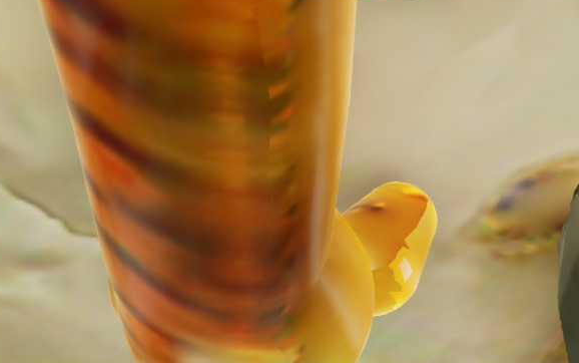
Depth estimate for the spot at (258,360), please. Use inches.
Looks like 4.2 inches.
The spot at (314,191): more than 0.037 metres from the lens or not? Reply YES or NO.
YES
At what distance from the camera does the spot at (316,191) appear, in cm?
It's 9.1 centimetres away.
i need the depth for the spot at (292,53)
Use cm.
Close to 7.4 centimetres.
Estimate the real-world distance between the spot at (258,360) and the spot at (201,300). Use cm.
Just about 1.5 centimetres.
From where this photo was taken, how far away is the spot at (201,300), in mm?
About 95 millimetres.
